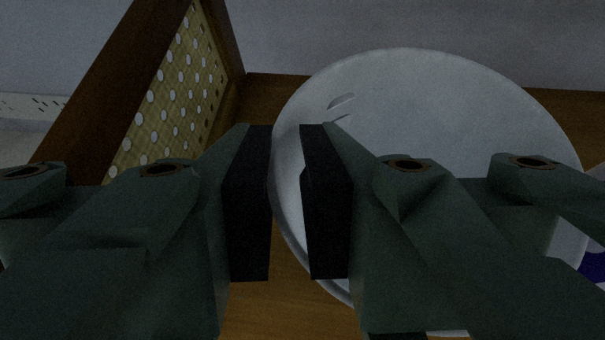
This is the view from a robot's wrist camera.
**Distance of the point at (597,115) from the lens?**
It's 21.3 cm away.

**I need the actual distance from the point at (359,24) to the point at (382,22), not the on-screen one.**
Close to 2.2 cm.

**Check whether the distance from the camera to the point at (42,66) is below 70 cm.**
Yes

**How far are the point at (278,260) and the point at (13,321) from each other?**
About 16.4 cm apart.

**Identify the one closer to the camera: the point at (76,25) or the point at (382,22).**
That's the point at (382,22).

